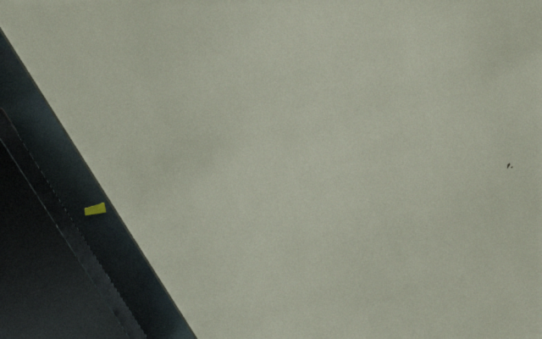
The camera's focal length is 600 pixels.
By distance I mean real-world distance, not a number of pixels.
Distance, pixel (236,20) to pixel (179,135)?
roughly 4.3 cm
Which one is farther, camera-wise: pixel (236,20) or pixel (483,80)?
pixel (483,80)
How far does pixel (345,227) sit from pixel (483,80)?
roughly 8.1 cm
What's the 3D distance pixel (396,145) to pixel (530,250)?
roughly 8.3 cm
